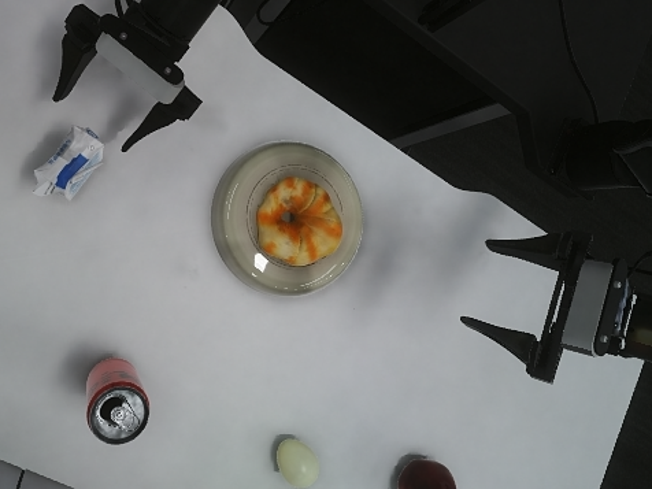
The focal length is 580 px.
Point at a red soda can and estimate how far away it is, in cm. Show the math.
Pixel: (110, 381)
Opposite edges: (86, 401), (148, 401)
Span in the image = 148 - 86 = 62 px
Physical span ≈ 5.8 cm
Depth = focal length · physical span / span in the image = 580 · 5.8 / 62 = 54.3 cm
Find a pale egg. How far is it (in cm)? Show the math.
Pixel: (297, 455)
Opposite edges: (278, 463), (318, 463)
Span in the image = 318 - 278 = 40 px
Physical span ≈ 5.0 cm
Depth = focal length · physical span / span in the image = 580 · 5.0 / 40 = 72.5 cm
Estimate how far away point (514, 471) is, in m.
0.875
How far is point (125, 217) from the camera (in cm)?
69.7
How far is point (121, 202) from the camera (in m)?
0.696
